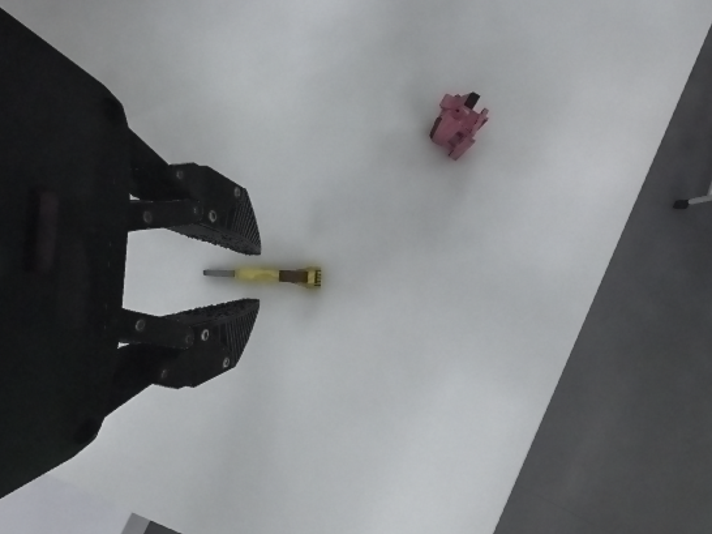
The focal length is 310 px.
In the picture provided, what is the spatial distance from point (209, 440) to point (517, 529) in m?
1.353

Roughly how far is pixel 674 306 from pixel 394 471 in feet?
5.056

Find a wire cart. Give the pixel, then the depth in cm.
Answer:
[708,197], 117.1 cm

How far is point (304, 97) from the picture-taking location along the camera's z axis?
26.3cm

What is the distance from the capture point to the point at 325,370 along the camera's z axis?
25.6 centimetres

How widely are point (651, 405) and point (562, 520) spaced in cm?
53.4

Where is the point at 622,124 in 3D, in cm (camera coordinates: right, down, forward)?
(24.8, -13.3, 31.1)

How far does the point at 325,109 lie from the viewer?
0.266 metres

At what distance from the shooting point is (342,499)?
254 mm

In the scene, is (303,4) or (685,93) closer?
(303,4)

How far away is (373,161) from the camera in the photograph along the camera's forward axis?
0.271 metres

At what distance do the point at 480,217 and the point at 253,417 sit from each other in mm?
255

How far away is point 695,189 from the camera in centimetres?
130.0

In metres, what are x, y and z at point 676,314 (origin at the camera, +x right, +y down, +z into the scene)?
(1.205, 0.179, 1.264)

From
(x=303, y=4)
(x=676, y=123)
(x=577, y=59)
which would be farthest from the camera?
(x=676, y=123)

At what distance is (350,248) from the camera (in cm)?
26.4

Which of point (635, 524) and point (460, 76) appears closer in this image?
point (460, 76)

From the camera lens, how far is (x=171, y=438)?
0.771ft
